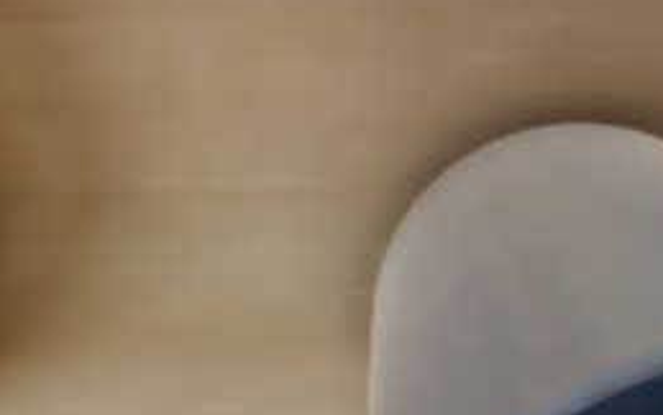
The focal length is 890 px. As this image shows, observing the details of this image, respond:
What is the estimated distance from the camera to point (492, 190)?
0.14 meters

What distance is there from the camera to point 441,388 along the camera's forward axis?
98 millimetres

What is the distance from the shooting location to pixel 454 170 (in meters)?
0.17

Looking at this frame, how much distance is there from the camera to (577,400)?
78mm

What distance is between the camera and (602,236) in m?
0.10

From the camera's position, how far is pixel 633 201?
0.11 m

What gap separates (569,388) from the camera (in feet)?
0.26

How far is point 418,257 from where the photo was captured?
0.14m
